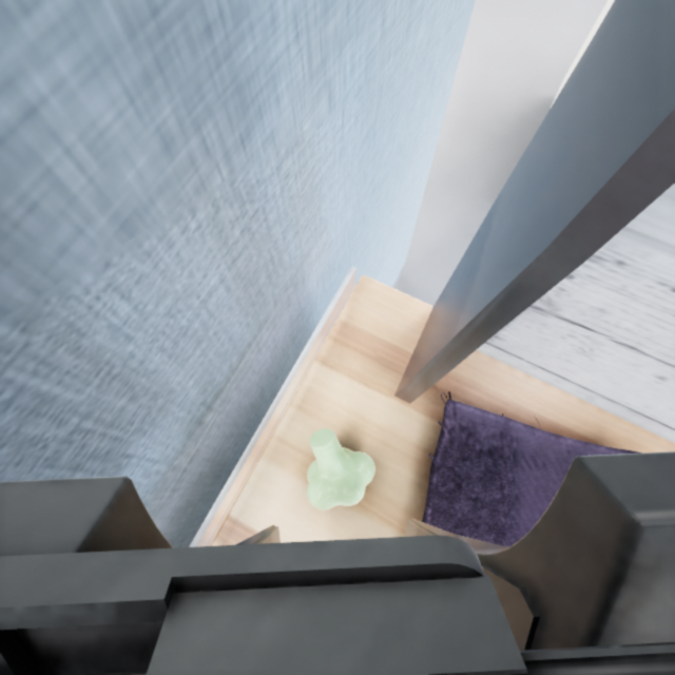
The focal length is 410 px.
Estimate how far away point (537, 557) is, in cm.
6.2
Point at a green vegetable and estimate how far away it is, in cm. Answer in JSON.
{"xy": [346, 483], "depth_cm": 18.4}
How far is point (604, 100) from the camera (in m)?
0.073
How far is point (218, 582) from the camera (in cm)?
3.7
